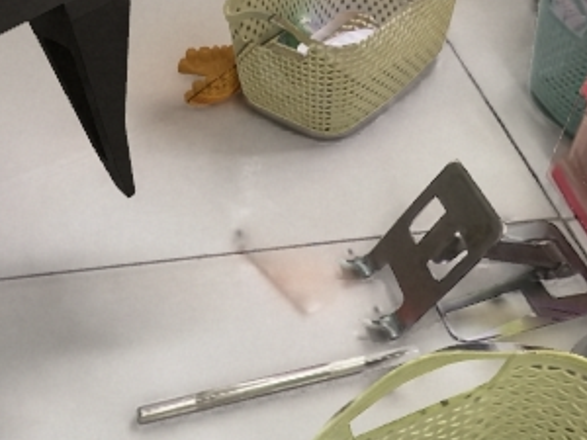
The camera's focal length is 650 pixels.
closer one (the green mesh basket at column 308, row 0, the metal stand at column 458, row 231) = metal stand
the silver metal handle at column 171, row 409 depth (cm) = 30
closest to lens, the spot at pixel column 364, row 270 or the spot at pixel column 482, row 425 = spot at pixel column 482, row 425
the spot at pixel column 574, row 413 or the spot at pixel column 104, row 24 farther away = spot at pixel column 574, row 413
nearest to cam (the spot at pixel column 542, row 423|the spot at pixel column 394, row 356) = spot at pixel column 542, row 423
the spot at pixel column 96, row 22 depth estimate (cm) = 19
